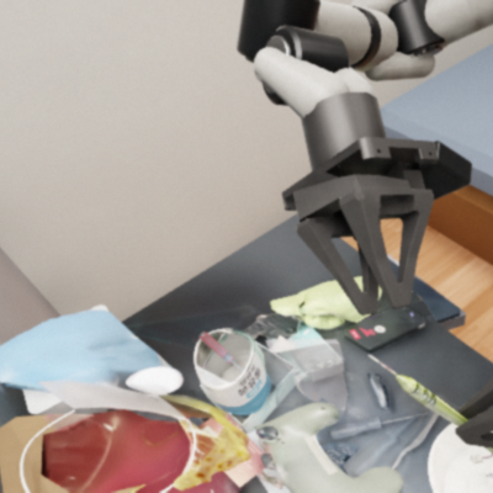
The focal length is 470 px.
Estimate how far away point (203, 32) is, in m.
1.458
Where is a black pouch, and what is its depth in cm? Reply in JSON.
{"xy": [265, 327], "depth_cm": 82.2}
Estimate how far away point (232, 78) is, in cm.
159.1
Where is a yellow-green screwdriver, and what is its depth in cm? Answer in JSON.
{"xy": [436, 404], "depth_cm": 30.0}
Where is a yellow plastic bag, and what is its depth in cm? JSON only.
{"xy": [226, 450], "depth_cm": 57.4}
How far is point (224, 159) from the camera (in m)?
1.738
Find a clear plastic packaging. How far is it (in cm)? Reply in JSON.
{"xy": [317, 381], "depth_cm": 71.2}
